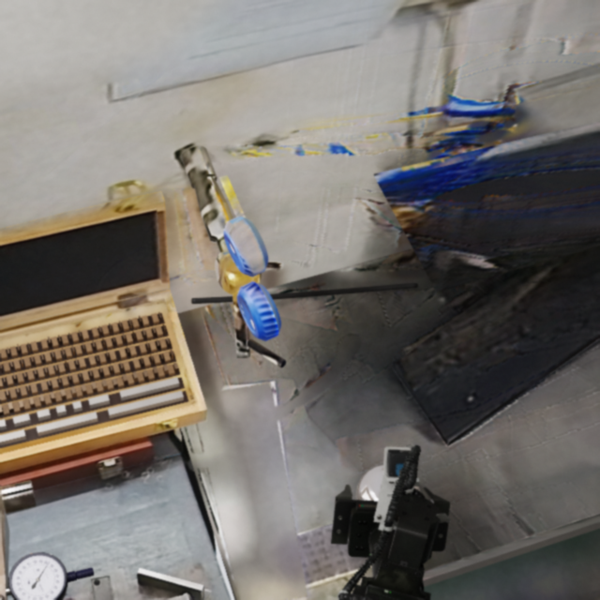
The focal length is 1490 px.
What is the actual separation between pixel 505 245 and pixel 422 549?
52.1 centimetres

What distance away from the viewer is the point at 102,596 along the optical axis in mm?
1738

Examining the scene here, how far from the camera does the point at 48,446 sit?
5.983 ft

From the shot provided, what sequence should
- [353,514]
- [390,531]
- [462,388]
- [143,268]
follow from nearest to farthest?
1. [390,531]
2. [353,514]
3. [143,268]
4. [462,388]

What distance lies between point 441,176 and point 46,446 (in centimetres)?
58.3

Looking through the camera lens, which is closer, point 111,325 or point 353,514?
point 353,514

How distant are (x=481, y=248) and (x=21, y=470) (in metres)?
0.67

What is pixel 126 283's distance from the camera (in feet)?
6.29

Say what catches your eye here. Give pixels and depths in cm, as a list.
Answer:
- reddish-brown box (147, 450): 188.4 cm
- wooden gauge block case (118, 390): 187.8 cm

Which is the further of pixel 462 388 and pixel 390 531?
pixel 462 388

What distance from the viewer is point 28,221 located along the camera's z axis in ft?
5.82

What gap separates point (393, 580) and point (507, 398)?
16.76 inches

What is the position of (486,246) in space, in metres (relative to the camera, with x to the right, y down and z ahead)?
(0.249, -0.072, 1.996)

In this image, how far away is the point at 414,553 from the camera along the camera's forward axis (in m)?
1.66

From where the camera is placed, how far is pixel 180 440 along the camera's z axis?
1.89 meters

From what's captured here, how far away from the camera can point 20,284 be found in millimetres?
1851

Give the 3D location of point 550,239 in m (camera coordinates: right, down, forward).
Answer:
(0.344, -0.083, 2.047)

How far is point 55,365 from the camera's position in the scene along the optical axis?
1879mm
